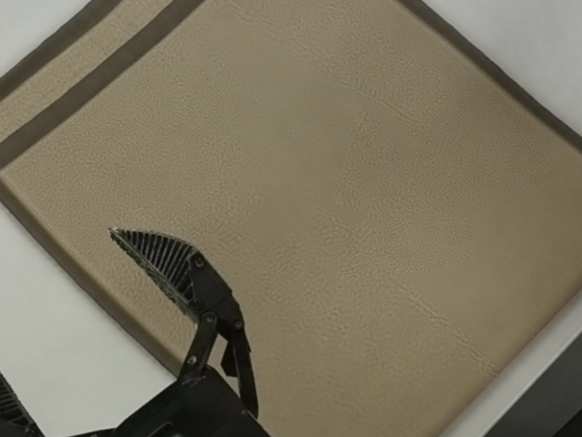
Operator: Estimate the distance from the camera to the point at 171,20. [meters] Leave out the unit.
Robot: 1.193
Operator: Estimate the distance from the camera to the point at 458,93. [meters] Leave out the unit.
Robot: 1.185
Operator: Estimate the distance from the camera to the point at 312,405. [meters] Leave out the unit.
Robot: 1.095
